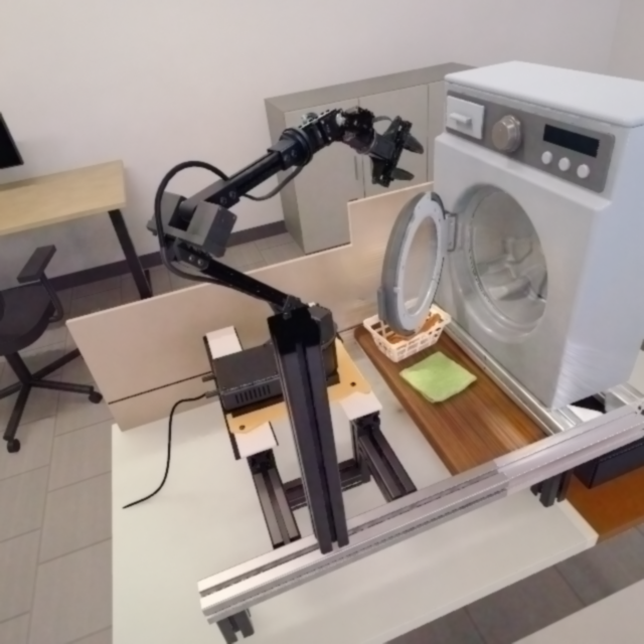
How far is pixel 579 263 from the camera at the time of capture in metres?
0.637

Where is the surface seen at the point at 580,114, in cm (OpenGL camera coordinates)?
(30.7, 24.7, -58.8)

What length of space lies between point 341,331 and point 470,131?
479 millimetres

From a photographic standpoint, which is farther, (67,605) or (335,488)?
(67,605)

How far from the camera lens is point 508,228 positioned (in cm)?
93.9

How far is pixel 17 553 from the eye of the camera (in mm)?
1702

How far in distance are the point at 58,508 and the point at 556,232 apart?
192.3 cm

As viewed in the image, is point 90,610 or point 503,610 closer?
point 503,610

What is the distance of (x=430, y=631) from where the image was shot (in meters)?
1.366

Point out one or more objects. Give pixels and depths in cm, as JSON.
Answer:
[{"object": "light green towel", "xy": [442, 376], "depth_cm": 91.5}, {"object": "washing machine dial", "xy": [501, 131], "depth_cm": 69.8}, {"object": "white basket", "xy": [416, 347], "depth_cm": 97.8}, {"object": "washing machine door", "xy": [398, 300], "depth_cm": 77.4}, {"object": "washing machine soap drawer", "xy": [466, 114], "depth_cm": 78.6}]

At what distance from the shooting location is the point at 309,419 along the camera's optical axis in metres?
0.514

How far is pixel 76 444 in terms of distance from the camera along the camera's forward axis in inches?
82.24

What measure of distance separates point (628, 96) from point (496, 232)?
1.167ft

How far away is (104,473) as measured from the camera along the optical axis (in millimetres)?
1945

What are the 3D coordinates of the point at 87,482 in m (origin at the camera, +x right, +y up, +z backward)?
(-0.911, -0.622, -1.919)

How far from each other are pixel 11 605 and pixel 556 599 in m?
1.652

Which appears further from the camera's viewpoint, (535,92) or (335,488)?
(535,92)

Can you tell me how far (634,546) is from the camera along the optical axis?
4.887 ft
